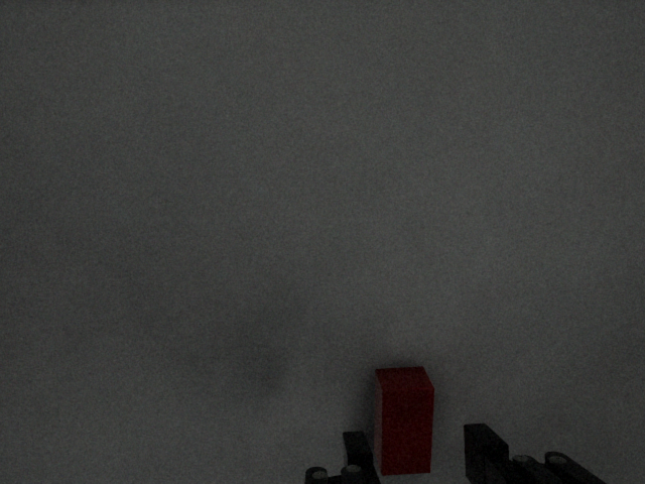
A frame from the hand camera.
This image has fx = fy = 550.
Q: Set the gripper width for the brick near (x=400, y=416): how wide is it?
A: 23 mm
Q: Figure out the length of the brick near (x=400, y=416).
A: 26 mm B: 42 mm
A: B
Q: From this vantage point, how far off is the brick near (x=400, y=416)?
A: 108 mm B: 56 mm C: 207 mm D: 29 mm
A: C
